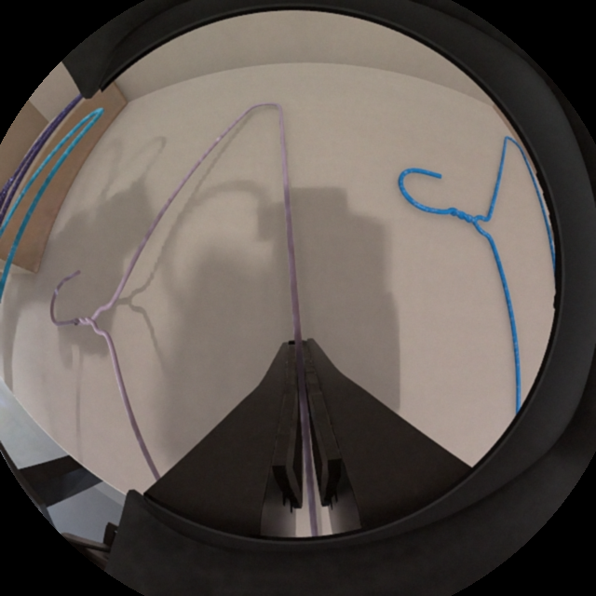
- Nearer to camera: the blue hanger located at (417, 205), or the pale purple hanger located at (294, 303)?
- The pale purple hanger sits closer.
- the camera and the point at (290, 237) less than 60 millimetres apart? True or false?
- False.
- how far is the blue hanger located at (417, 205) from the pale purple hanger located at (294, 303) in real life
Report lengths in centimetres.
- Best guess: 12.2 centimetres.
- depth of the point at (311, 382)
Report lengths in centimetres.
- That's 5.8 centimetres.
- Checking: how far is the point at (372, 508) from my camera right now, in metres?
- Around 0.022 metres.
